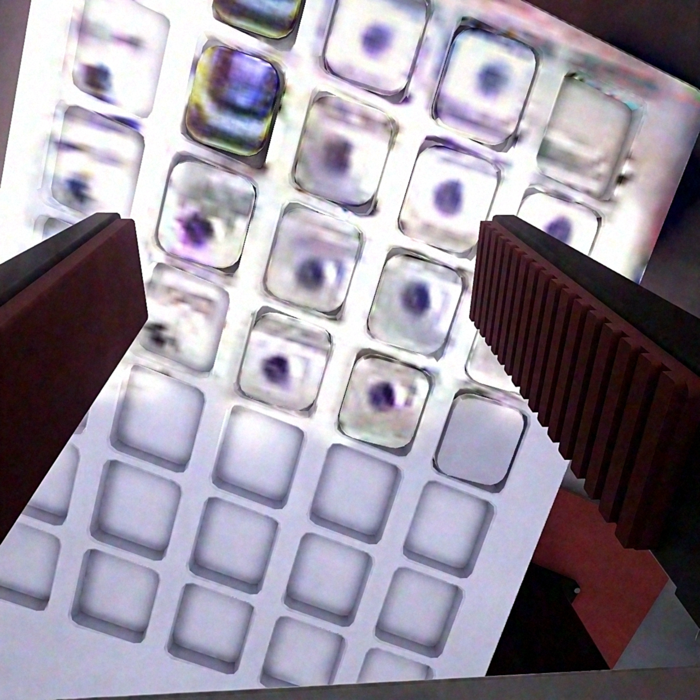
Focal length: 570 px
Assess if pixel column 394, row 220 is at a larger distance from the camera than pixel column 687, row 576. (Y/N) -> Y
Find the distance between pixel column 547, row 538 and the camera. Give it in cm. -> roughly 95.8 cm
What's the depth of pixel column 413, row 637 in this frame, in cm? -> roughly 37.4 cm
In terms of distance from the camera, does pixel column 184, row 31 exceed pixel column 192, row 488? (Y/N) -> N
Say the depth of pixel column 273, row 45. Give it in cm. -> roughly 29.7 cm
